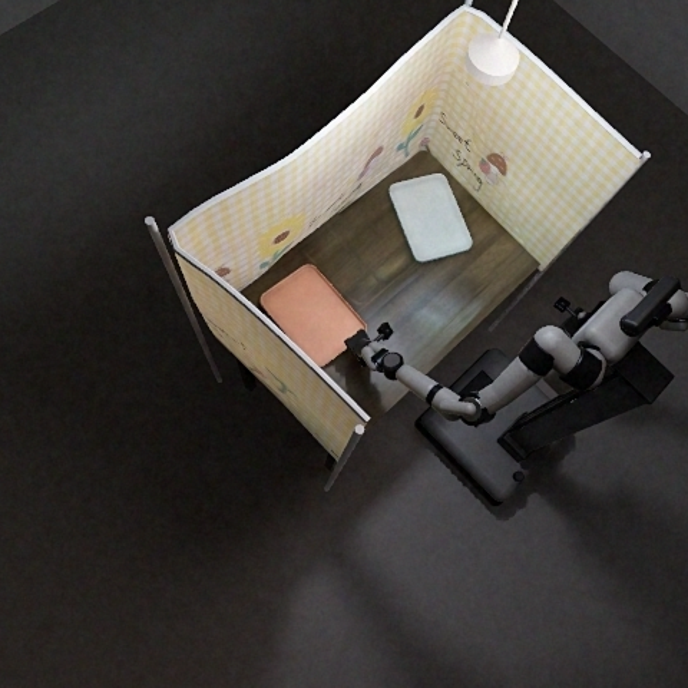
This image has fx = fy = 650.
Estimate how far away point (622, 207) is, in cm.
330.8
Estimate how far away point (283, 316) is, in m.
2.07
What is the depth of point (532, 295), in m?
3.08
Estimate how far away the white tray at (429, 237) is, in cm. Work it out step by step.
Physical span ~ 30.1 cm
Edges: (415, 177), (445, 255)
Span in the image = sqrt((445 - 415)**2 + (255 - 177)**2) = 84 px
Depth = focal length * physical span / span in the image = 650 * 30.1 / 84 = 232.9 cm
